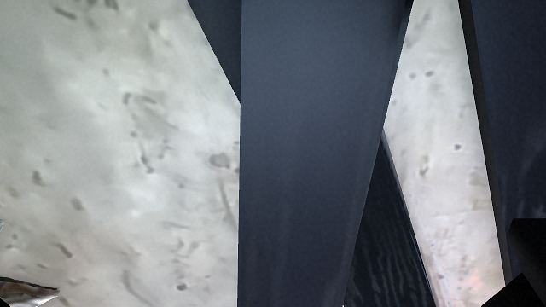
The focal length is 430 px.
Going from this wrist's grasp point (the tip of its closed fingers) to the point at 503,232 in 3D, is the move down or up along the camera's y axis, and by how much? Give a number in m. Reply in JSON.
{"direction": "down", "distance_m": 0.032}

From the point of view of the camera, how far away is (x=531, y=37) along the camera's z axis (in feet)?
0.587

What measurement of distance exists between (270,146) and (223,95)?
2.65 inches

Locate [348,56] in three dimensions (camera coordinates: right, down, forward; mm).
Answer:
(24, -30, 135)

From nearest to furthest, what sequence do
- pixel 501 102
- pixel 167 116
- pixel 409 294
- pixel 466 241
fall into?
pixel 501 102
pixel 167 116
pixel 409 294
pixel 466 241

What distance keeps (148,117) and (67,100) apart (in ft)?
0.129

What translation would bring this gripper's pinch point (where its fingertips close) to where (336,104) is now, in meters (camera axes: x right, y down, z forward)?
(0.026, -0.028, 0.063)

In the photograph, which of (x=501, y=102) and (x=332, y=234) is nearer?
(x=332, y=234)

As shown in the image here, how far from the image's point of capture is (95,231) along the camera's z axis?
0.255 m

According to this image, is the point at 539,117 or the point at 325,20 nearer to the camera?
the point at 325,20

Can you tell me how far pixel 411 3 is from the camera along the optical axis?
142 millimetres

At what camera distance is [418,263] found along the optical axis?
0.738ft

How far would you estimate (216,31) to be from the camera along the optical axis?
162 millimetres

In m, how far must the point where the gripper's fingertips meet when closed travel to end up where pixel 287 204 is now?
0.086

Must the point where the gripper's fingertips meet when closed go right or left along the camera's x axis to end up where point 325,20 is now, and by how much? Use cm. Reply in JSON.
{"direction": "right", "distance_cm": 2.0}

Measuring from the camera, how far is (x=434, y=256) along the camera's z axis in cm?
26.5

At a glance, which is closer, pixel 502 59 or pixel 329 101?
pixel 329 101

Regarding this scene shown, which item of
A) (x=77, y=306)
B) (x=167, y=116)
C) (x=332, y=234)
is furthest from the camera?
(x=77, y=306)

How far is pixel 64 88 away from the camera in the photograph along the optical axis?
20.9cm

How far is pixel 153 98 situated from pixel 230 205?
75 millimetres

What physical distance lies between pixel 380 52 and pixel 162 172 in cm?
14.2

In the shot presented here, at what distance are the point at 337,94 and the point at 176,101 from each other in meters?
0.098

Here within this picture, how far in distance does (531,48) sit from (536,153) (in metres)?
0.055

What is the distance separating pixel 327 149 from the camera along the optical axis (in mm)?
153

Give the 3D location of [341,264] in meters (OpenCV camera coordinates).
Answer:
(0.029, 0.047, 0.183)

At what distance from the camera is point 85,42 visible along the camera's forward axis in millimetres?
197

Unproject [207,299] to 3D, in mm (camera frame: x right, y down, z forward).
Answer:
(-43, 97, 287)
